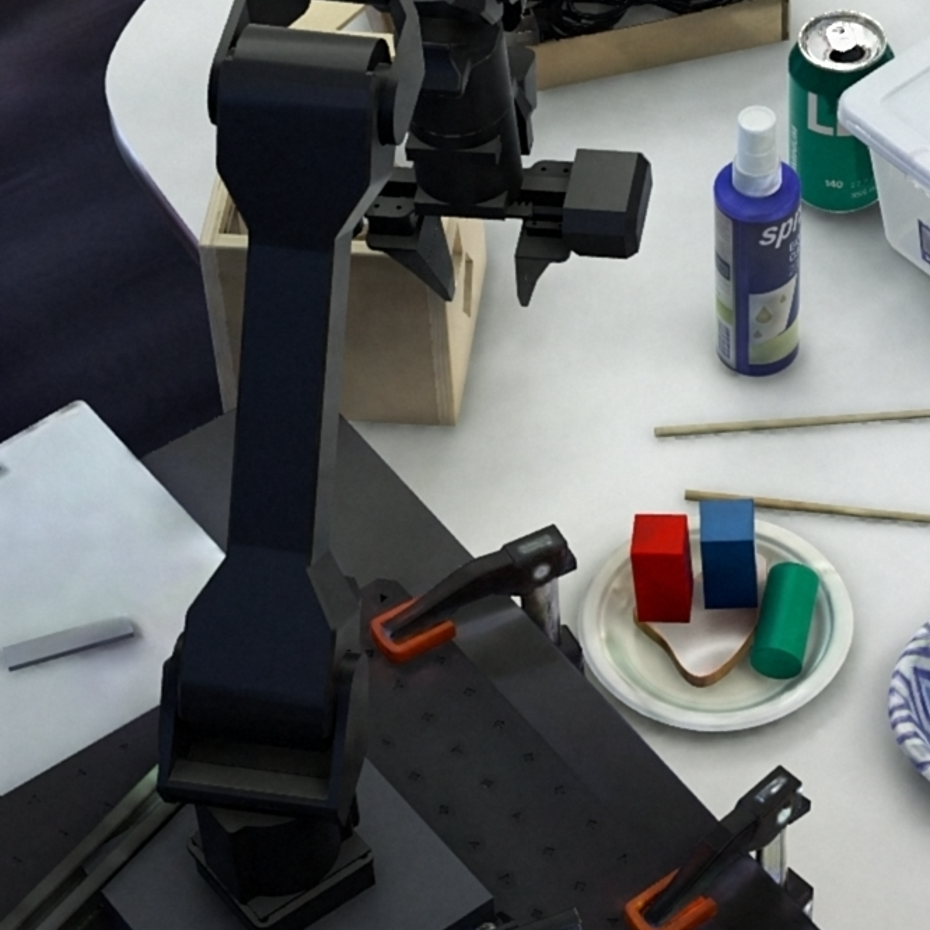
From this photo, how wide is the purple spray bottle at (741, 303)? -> 0.05 m
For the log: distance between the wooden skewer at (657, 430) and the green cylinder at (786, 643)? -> 0.20 m
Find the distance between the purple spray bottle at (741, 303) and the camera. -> 2.11 m
